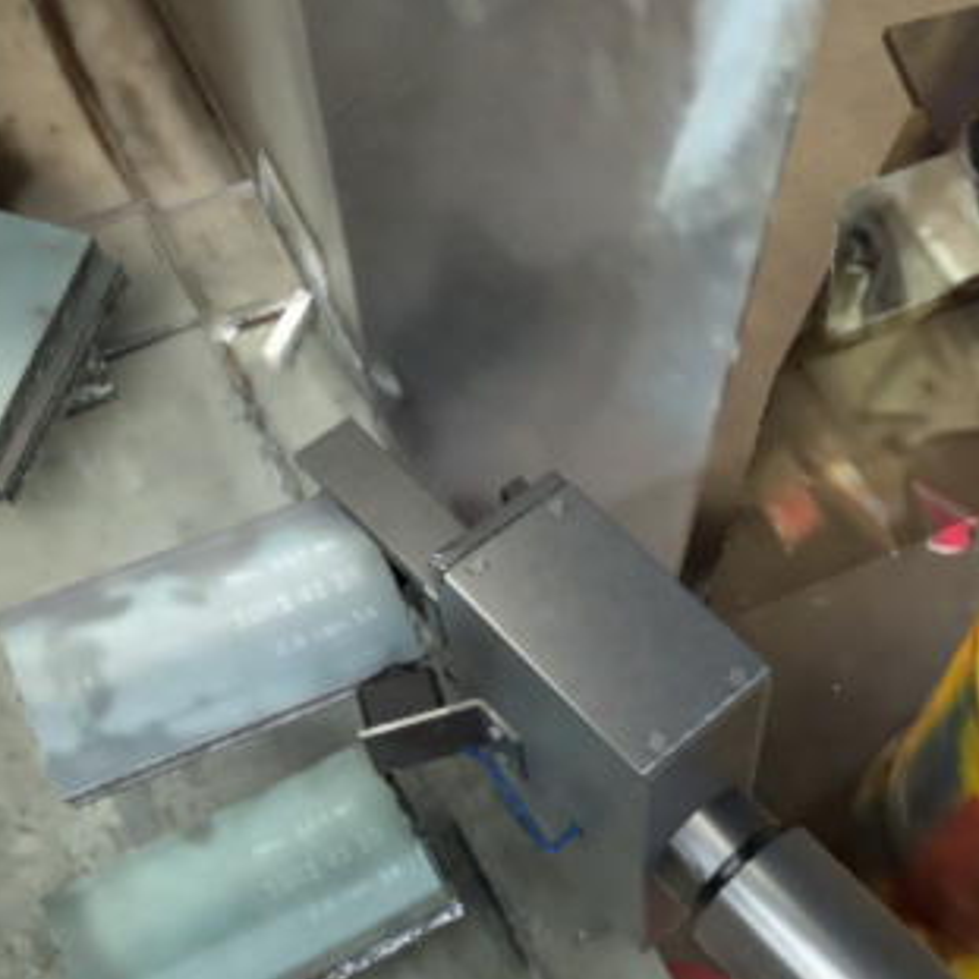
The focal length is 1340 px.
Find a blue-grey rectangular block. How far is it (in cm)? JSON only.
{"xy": [206, 672], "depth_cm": 40.4}
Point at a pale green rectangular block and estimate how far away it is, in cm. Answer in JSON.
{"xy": [228, 886], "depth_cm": 43.5}
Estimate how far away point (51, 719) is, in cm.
39.5
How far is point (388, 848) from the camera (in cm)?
44.5
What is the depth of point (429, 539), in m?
0.411
